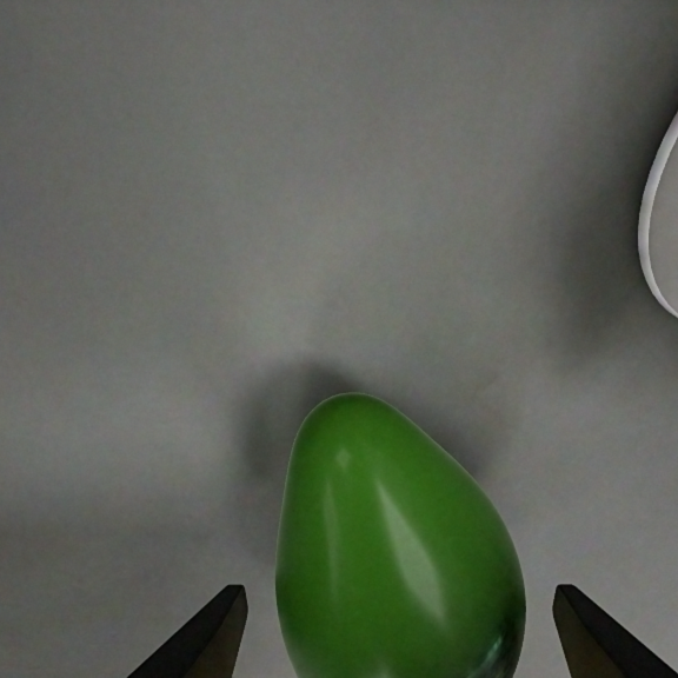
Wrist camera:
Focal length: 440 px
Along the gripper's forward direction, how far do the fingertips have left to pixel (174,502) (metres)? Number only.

0.017

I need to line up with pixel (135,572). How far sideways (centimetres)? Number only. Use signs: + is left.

+7.9

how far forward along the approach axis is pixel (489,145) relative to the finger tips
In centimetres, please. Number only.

1.9

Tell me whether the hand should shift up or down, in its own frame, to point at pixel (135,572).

down

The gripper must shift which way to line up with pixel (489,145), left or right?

right

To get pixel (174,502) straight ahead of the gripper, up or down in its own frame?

up

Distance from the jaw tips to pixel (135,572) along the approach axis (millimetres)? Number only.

18

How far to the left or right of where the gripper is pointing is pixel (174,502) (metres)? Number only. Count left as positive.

+0.062

